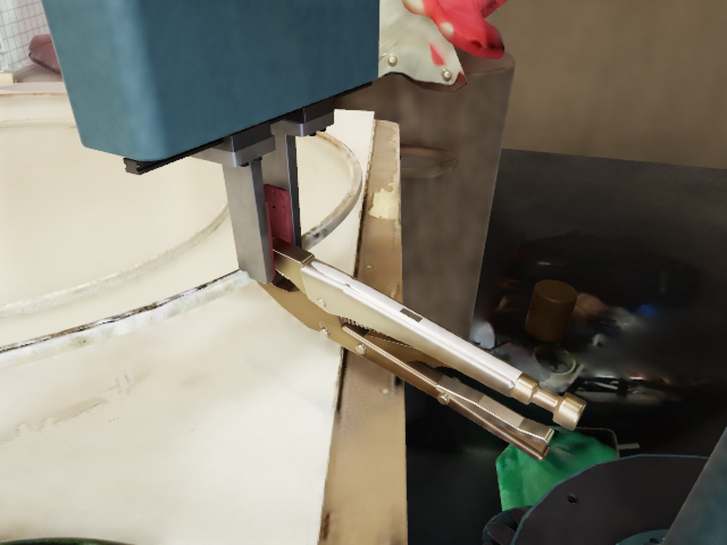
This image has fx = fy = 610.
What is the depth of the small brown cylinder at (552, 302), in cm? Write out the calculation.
Real size ≈ 13.1 cm
Opposite edges: (543, 341), (558, 281)
Size in pixels = √((558 - 543)² + (341 - 281)²) = 62 px
Distance from the camera = focal length · real size / size in pixels = 610 · 13.1 / 62 = 128.9 cm
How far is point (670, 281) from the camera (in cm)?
152.8
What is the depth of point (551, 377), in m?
1.191
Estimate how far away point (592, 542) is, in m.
0.585
